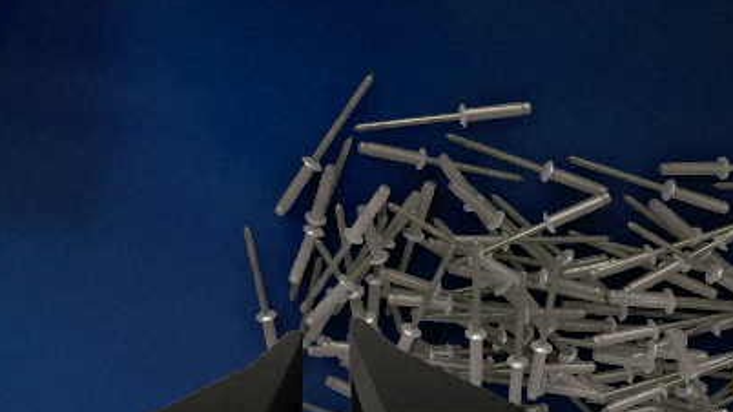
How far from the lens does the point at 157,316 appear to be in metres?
0.242

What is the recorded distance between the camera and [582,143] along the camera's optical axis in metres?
0.221

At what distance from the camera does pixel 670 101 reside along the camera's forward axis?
0.711ft

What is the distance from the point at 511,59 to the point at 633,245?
0.221 ft

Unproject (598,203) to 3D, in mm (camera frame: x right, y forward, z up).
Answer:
(61, 219, 1)

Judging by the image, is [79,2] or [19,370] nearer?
[79,2]

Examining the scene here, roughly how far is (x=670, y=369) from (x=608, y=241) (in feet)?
0.153

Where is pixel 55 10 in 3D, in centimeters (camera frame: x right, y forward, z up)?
(-7.8, 20.0, 4.9)

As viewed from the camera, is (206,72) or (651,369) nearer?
(206,72)

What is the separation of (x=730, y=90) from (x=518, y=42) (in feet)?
0.189

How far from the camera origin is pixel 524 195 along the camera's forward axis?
8.97 inches

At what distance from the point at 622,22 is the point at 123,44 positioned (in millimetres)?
127

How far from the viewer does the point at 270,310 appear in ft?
0.787

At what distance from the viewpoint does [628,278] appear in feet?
0.791

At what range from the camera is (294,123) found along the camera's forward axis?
0.708ft

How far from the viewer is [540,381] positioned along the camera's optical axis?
23.8 centimetres
